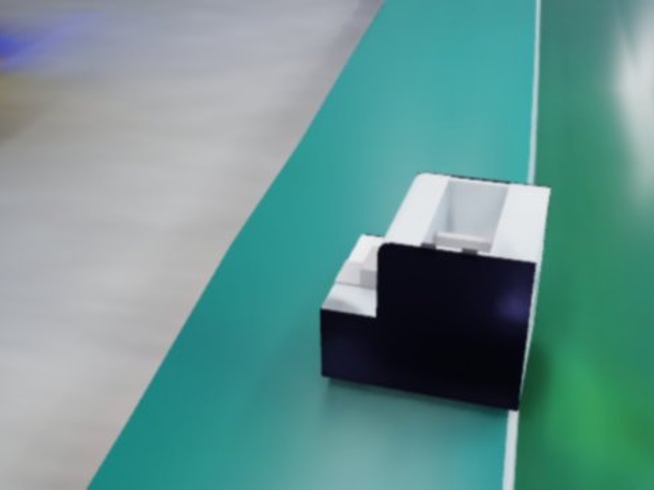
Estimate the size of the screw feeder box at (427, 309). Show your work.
Physical size: about 19.4 cm
Edge pixels: (413, 393), (452, 175)
Size in the image = sqrt((452 - 413)^2 + (393 - 175)^2) = 221 px
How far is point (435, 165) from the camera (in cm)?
116.9
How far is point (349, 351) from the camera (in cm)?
74.2
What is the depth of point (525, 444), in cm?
71.5
